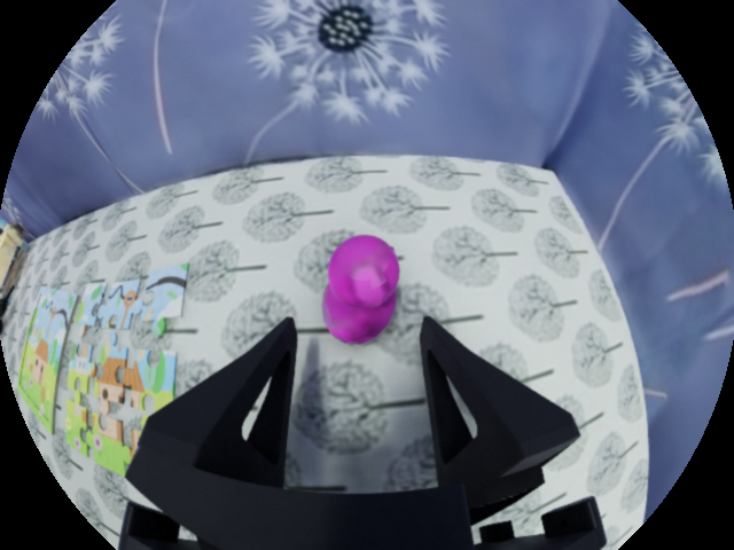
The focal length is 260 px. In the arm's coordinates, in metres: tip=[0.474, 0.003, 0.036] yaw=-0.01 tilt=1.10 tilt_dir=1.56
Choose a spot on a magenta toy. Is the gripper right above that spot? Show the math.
Magenta toy: at (371, 305)
Spot straight below the gripper: (358, 332)
Gap right in the picture ≈ 0.007 m
Gap up in the picture ≈ 0.011 m
Picture right, in the arm's axes = (cos(yaw), sin(yaw)) = (cos(-0.01), sin(-0.01)) = (1.000, -0.010)
Picture up, in the arm's axes = (-sin(yaw), cos(yaw)) = (0.010, 1.000)
Move = gap right × picture right + gap up × picture up = 0.007 × (1.000, -0.010) + 0.011 × (0.010, 1.000) = (0.007, 0.011) m
Target = tip + move = (0.474, 0.003) + (0.007, 0.011) = (0.481, 0.014) m
Distance to move = √(0.007² + 0.011²) = 0.013 m
Lined up (within 0.02 m)? 0.013 < 0.02, so yes
